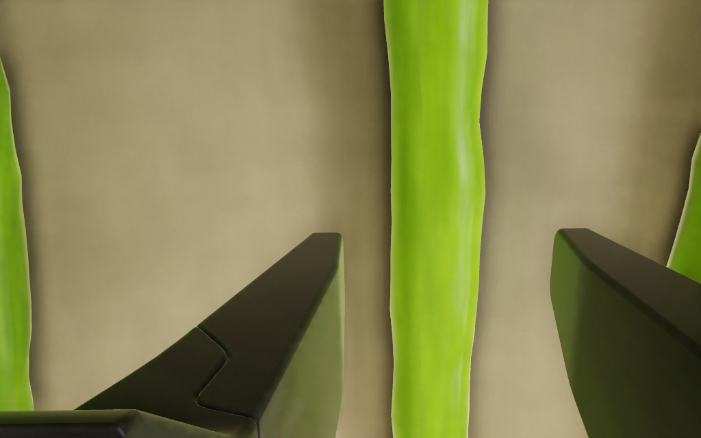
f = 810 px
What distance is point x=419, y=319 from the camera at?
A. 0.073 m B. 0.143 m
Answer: B
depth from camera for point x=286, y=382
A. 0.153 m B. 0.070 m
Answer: B
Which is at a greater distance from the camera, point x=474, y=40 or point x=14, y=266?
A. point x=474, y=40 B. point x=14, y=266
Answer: B
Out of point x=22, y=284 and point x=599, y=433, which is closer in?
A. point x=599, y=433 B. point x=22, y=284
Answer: A
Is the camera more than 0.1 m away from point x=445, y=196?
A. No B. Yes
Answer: B
